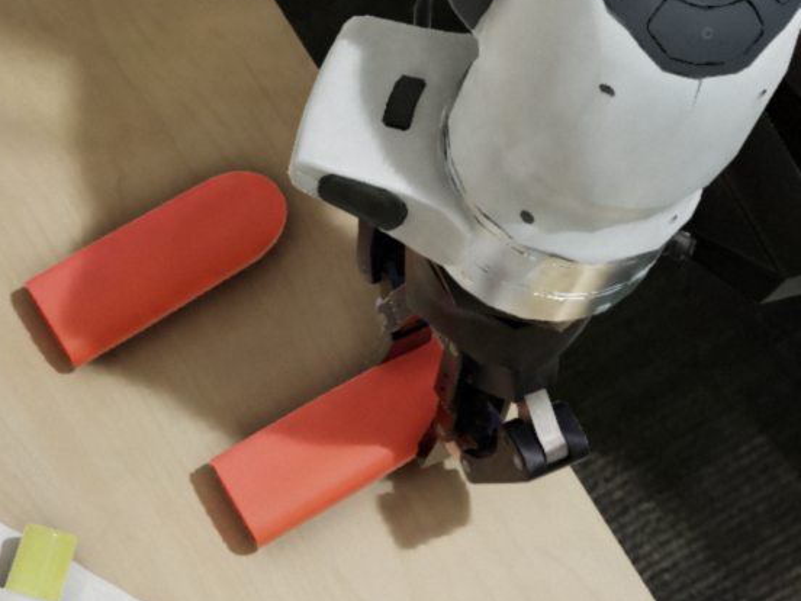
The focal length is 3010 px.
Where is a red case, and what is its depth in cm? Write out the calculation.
Location: (331, 462)
Endpoints: (320, 396), (370, 484)
Apparent span = sqrt((370 - 320)^2 + (484 - 396)^2) = 101 px
Actual span ≈ 4.0 cm
Depth = focal length * actual span / apparent span = 3010 * 4.0 / 101 = 119.2 cm
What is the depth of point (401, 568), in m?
1.199
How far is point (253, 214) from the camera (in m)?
1.218
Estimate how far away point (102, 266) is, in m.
1.212
